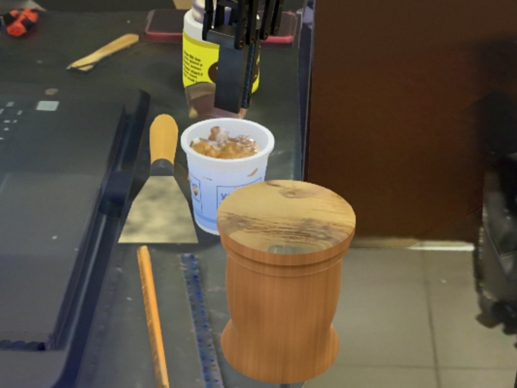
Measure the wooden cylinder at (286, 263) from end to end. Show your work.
Physical size ≈ 13.8 cm
Edge pixels: (286, 179), (286, 383)
Apparent size = 383 − 179 = 204 px
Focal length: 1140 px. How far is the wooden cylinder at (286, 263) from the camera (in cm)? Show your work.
Distance = focal length × physical size ÷ apparent size = 1140 × 13.8 ÷ 204 = 77.1 cm
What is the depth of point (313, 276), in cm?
74.0
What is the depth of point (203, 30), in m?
0.951
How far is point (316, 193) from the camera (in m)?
0.780
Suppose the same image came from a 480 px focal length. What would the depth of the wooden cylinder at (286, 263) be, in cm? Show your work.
Distance = focal length × physical size ÷ apparent size = 480 × 13.8 ÷ 204 = 32.5 cm
